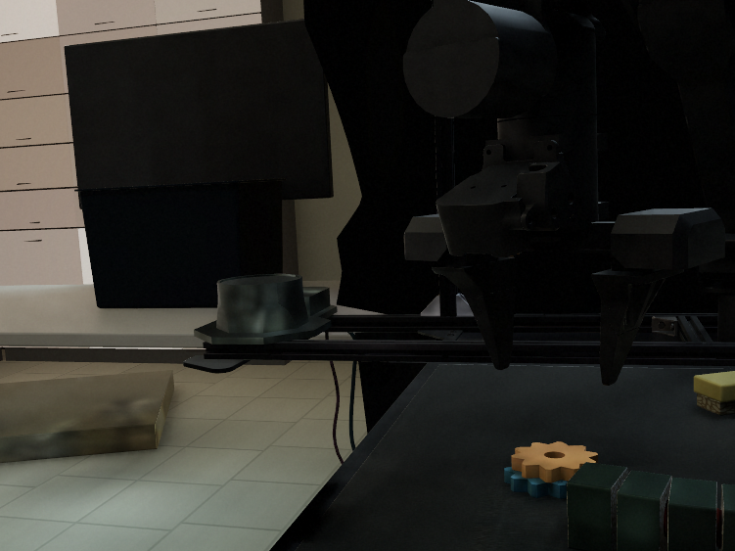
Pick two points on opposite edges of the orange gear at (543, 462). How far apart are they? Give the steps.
Physical size ≈ 5.3 cm
Opposite edges: (511, 464), (597, 460)
Size in the image = √((597 − 511)² + (464 − 460)²) = 86 px
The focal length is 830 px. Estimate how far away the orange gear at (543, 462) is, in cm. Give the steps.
Depth = focal length × physical size ÷ size in the image = 830 × 5.3 ÷ 86 = 51.2 cm
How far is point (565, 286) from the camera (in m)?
1.03
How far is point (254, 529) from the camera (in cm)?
232.1
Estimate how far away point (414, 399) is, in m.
0.74
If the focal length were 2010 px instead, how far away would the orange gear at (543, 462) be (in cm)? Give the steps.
Depth = focal length × physical size ÷ size in the image = 2010 × 5.3 ÷ 86 = 123.9 cm
